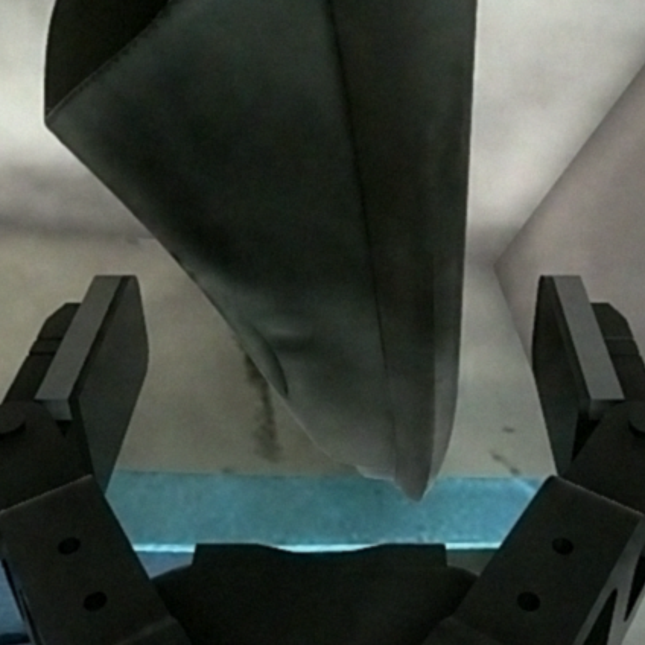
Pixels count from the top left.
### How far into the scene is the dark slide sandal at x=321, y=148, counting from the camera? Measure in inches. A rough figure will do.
Roughly 5 in from the viewpoint.

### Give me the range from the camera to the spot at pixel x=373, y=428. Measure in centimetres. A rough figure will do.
It's roughly 19 cm from the lens.

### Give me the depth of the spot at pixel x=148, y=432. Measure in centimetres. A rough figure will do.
Depth: 23 cm.

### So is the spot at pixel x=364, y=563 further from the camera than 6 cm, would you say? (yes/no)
Yes.

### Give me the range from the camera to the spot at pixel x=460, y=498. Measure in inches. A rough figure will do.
About 10 in.

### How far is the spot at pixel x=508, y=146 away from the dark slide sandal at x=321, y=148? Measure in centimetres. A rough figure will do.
Estimated: 16 cm.

